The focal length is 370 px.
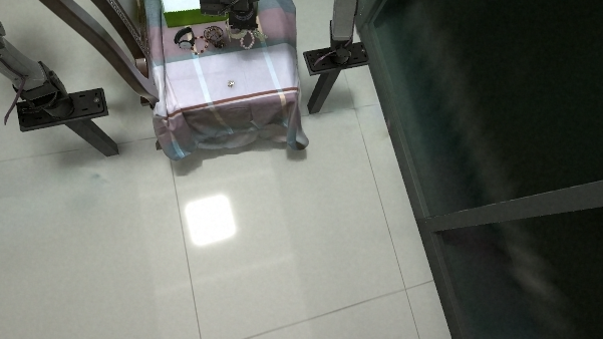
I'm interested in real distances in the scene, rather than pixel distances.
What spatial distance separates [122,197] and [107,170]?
117 mm

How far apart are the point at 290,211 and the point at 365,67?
0.763 meters

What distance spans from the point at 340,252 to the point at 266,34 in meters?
0.865

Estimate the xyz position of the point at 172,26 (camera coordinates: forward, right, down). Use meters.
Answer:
(1.127, -0.388, -0.431)

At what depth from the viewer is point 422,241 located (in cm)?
156.0

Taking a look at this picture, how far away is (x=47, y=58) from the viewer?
1.451 m

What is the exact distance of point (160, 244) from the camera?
4.508ft

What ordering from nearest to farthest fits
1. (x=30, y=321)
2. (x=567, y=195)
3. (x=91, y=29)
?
(x=91, y=29) < (x=567, y=195) < (x=30, y=321)

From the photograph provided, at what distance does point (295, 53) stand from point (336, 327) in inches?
39.98

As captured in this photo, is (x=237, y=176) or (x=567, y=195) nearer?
(x=567, y=195)

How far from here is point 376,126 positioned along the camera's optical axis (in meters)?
1.656

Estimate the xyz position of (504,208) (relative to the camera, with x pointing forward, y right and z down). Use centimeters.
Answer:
(107.1, 59.6, 11.3)

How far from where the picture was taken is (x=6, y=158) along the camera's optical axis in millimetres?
1345

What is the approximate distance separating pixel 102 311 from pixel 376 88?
4.524 feet

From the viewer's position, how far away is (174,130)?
1.124 m

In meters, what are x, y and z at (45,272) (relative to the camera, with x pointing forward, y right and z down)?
(1.288, -0.852, 0.342)

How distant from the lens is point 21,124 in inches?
38.96

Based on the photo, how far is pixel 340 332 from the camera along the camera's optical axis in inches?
55.90

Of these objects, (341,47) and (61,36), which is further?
(61,36)

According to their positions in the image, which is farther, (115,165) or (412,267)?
(412,267)

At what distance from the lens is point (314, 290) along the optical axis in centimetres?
143.8

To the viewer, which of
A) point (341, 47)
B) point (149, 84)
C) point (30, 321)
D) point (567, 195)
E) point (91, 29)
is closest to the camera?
point (91, 29)

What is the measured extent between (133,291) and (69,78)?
2.739ft
